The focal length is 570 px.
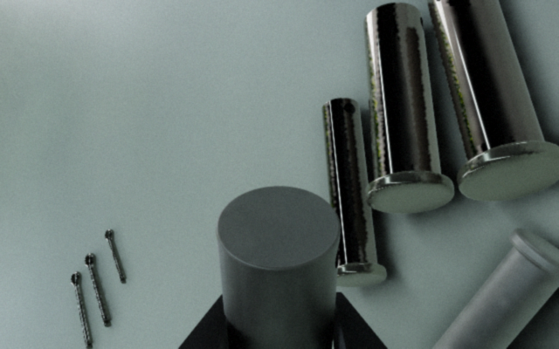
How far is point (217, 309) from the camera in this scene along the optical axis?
10.1cm

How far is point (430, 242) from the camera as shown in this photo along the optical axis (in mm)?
174

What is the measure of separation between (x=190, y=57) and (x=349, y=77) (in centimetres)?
12.1

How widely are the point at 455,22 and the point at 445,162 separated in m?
0.04

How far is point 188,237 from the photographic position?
269 millimetres

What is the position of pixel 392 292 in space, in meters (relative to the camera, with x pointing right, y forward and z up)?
(0.036, 0.179, -0.037)

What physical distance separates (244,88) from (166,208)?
0.07m

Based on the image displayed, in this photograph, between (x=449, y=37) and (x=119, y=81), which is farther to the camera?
(x=119, y=81)

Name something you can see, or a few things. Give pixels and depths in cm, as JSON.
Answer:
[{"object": "cotter pin", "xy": [114, 250], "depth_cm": 31.4}, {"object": "silver metal pin", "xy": [396, 27], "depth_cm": 17.9}, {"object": "thick pin", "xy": [265, 243], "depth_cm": 8.6}]

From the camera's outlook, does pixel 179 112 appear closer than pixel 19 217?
Yes

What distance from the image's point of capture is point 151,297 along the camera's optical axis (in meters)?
0.28

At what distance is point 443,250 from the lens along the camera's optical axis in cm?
17.0

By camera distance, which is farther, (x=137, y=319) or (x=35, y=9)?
(x=35, y=9)

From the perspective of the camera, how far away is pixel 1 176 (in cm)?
50.3

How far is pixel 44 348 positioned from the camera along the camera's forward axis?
35.6 cm

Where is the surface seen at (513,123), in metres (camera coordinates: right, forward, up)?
(0.058, 0.141, 0.013)

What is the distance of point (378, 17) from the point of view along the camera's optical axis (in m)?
0.18

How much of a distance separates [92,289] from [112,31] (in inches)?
7.03
